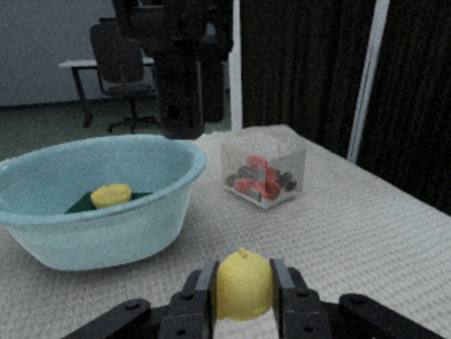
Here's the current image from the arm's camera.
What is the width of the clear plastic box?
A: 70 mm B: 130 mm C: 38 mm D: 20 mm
B
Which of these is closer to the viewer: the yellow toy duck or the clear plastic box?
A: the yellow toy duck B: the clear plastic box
A
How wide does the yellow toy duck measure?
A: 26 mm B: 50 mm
A
